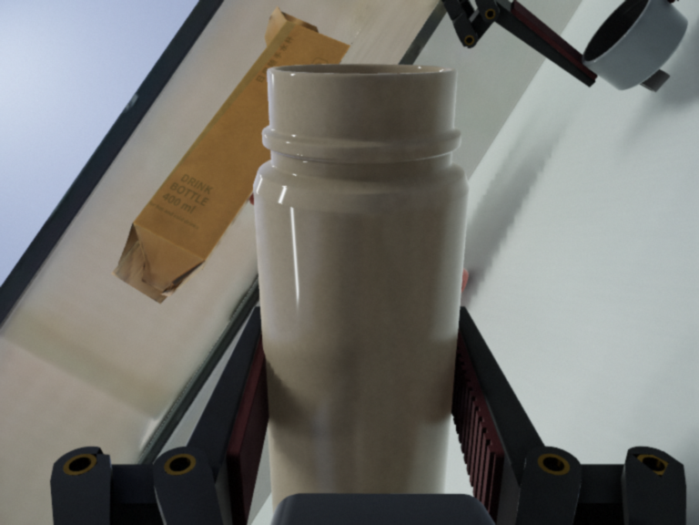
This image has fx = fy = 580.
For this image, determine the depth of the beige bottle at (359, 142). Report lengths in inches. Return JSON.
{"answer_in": 5.0}

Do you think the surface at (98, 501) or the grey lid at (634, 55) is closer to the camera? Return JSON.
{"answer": "surface at (98, 501)"}

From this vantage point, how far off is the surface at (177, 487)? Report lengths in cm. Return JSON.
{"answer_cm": 10.7}

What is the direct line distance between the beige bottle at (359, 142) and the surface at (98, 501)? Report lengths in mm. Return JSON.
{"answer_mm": 87}

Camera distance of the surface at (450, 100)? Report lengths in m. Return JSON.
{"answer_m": 0.136}

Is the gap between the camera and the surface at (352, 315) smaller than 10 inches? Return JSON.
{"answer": true}

